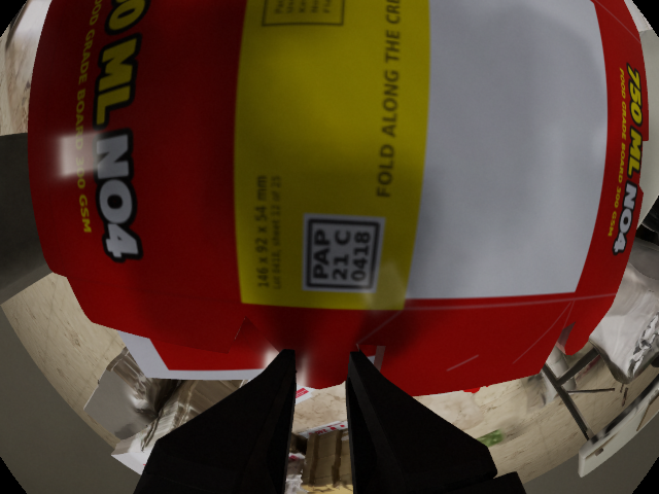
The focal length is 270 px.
Looking through the camera, the spot at pixel x=319, y=152 is about 3 in away.
The distance from the camera to the spot at pixel x=332, y=173 is 3 in.
A straight line from the spot at pixel x=319, y=152 to the spot at pixel x=629, y=215 would be 6 in long.
Measured from the camera, the spot at pixel x=404, y=179 is 3 in away.
